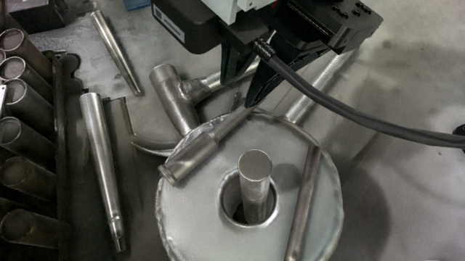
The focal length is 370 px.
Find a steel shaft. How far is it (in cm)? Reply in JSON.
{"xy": [129, 76], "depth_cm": 56.9}
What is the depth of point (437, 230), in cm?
47.3
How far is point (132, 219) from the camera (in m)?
0.502
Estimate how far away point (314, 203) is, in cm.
29.9
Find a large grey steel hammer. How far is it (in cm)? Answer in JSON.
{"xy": [178, 112], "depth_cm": 51.1}
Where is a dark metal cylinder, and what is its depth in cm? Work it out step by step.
Pixel: (19, 171)
Edges: (25, 193), (36, 164)
Apparent size = √((36 - 25)² + (193 - 164)²) = 31 px
Physical size ≈ 3.7 cm
Distance from the camera = focal length · physical size / apparent size = 370 · 3.7 / 31 = 44.2 cm
